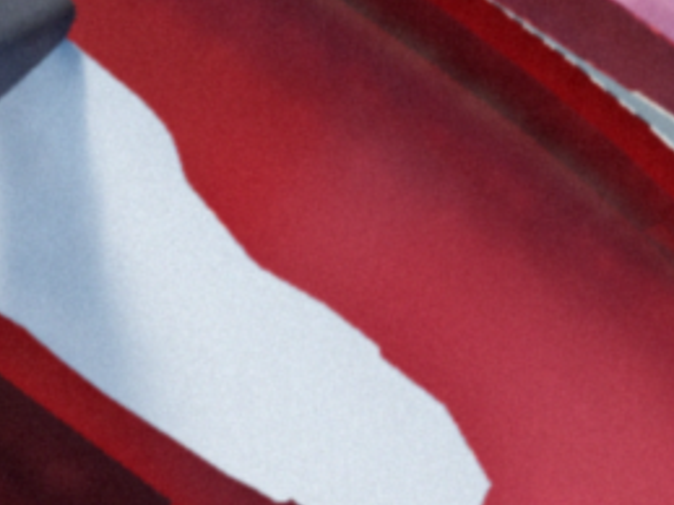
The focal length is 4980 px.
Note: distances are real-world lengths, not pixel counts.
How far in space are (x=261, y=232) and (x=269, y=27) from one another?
0.02m

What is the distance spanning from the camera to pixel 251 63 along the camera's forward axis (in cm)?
47.5

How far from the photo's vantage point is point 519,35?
0.45 meters

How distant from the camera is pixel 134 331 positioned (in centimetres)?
43.8

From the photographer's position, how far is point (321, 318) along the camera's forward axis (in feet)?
1.40

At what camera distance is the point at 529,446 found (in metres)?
0.46

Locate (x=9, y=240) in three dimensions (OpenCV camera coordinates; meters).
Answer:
(-0.029, -0.001, 0.444)

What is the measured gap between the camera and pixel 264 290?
0.43 m

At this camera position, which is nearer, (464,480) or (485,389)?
(464,480)

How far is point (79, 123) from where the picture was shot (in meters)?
0.44

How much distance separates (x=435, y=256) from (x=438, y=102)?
0.57 inches

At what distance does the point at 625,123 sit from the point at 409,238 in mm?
33

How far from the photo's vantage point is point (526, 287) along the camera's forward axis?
1.514ft

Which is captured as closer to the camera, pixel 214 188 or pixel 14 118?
pixel 14 118

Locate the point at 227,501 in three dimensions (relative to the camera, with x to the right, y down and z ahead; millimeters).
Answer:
(-10, 23, 470)

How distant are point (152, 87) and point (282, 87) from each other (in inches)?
0.57

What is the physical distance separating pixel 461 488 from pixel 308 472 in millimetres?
16

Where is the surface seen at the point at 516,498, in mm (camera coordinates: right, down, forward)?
(17, 23, 460)

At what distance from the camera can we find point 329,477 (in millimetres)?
428
